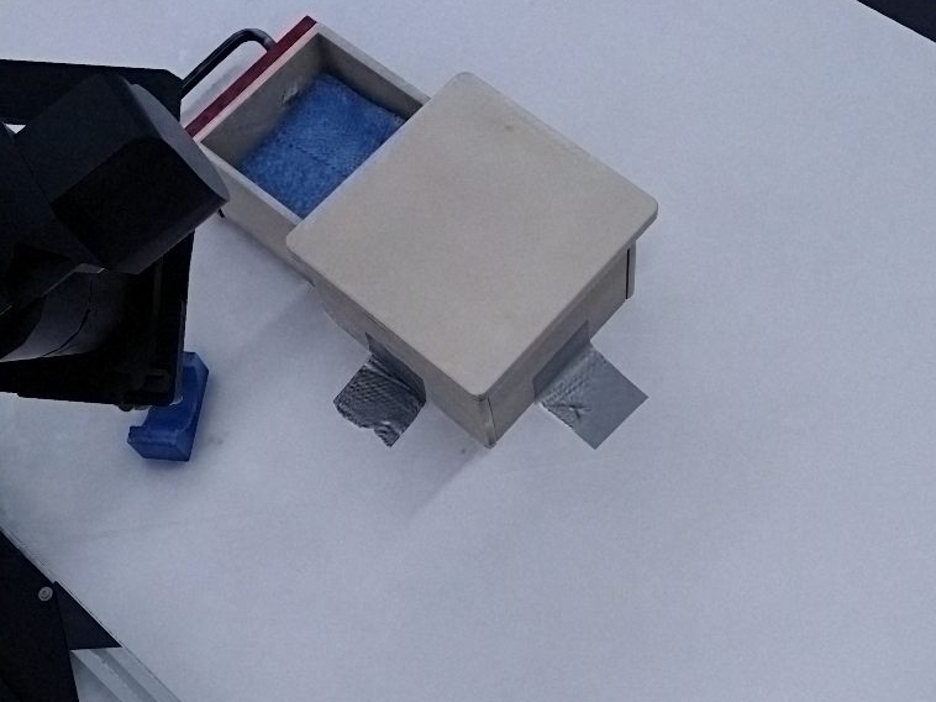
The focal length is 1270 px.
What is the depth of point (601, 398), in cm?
75.3
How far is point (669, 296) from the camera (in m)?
0.779
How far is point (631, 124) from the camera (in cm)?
83.8
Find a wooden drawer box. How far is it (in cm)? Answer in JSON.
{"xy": [435, 221], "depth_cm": 69.7}
